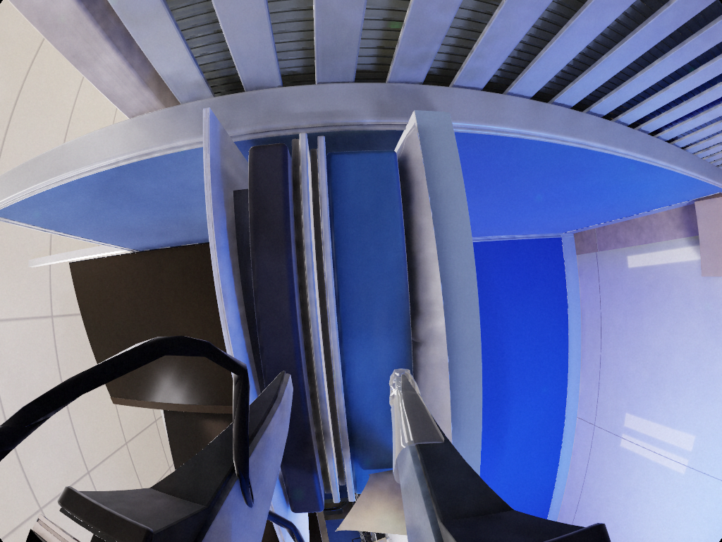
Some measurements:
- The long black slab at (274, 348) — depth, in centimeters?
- Approx. 12.7cm
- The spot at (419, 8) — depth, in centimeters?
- Approx. 11.7cm
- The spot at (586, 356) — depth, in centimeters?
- Approx. 80.3cm
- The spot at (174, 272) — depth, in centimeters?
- Approx. 49.6cm
